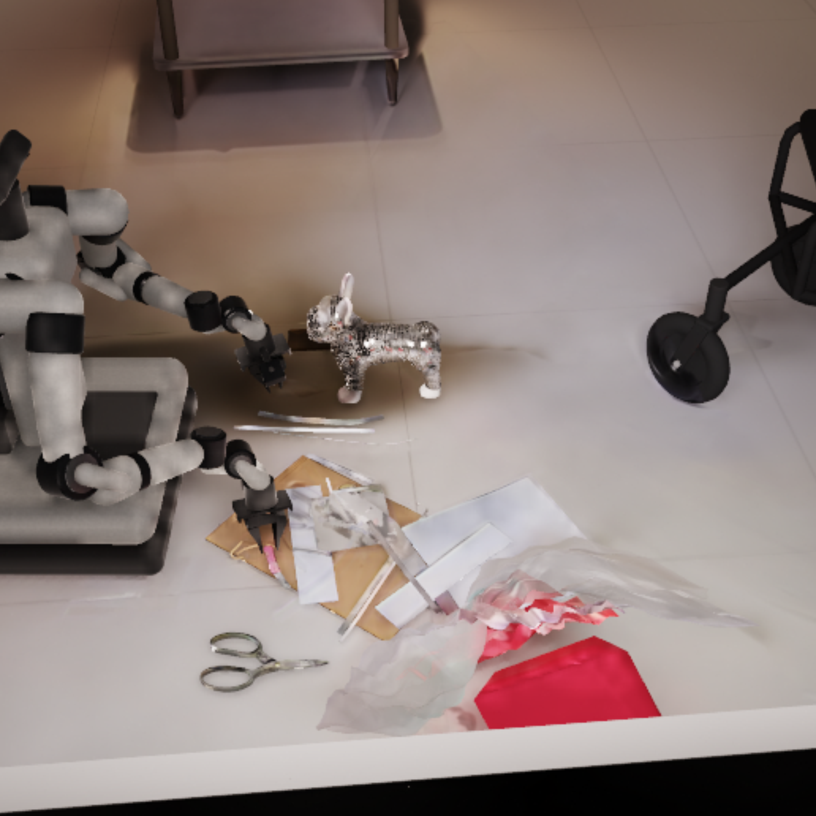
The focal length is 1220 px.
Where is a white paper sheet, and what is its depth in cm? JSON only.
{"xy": [505, 511], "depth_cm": 237.6}
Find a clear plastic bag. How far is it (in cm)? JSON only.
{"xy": [473, 633], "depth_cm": 191.8}
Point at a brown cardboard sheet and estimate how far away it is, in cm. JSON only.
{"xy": [351, 573], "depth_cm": 225.2}
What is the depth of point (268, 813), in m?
1.035
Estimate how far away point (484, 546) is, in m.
2.297
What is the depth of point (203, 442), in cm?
212.1
